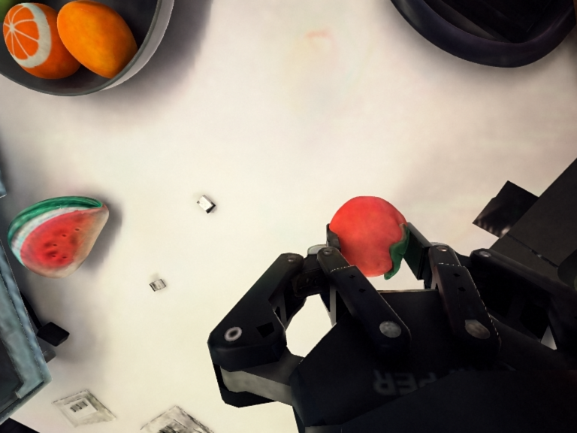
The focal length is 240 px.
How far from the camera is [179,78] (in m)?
0.258

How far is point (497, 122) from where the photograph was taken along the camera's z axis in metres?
0.189

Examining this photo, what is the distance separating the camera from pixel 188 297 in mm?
357

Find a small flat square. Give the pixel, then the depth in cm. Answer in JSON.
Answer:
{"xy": [83, 407], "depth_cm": 51.4}

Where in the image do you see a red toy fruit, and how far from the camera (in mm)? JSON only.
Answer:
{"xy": [362, 231], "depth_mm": 133}

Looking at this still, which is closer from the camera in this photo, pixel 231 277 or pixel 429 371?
pixel 429 371

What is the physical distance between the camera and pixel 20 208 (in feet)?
1.244

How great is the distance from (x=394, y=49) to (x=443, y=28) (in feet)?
0.144

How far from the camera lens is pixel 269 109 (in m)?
0.243

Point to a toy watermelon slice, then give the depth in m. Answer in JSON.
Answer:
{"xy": [46, 250], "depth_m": 0.316}

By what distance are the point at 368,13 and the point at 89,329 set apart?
0.572m

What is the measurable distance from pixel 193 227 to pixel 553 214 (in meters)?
1.262

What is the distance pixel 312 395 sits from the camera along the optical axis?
60 millimetres

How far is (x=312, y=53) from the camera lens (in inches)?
8.50

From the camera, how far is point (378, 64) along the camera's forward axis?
203 mm

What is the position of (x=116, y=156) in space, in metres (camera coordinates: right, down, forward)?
(-0.192, -0.070, 0.310)

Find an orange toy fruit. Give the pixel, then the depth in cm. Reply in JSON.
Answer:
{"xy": [99, 49], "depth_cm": 22.3}

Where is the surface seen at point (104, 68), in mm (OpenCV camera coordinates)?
(-156, -130, 236)

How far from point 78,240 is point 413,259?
1.203ft

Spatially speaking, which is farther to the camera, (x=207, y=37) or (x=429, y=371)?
(x=207, y=37)

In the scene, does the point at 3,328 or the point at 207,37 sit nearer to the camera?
the point at 207,37
